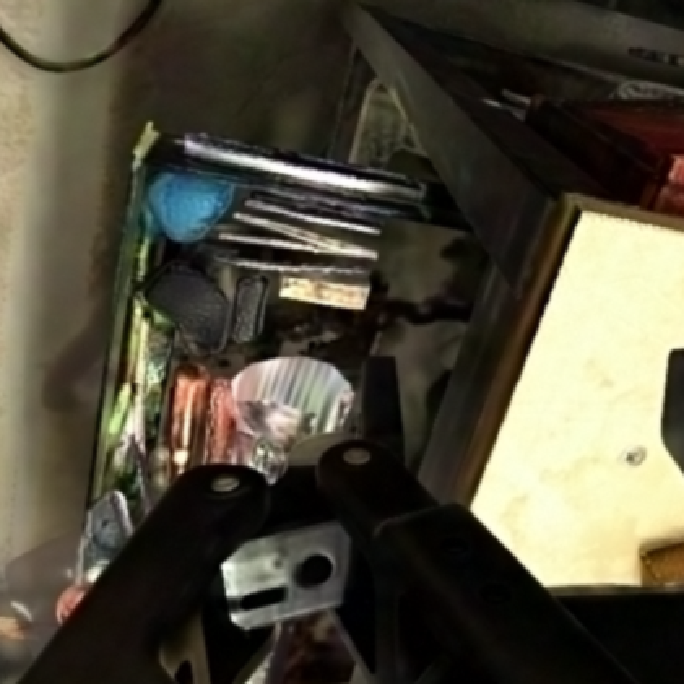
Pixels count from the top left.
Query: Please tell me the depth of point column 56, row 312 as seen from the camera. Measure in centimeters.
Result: ~122.4 centimeters
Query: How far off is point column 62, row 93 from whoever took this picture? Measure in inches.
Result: ~42.3 inches
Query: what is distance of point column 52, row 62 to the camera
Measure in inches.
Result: ~41.2 inches
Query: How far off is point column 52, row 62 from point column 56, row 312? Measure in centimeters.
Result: ~36.5 centimeters
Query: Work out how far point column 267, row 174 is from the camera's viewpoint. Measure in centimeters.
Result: ~39.2 centimeters
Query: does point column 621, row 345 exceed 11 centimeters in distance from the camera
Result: yep
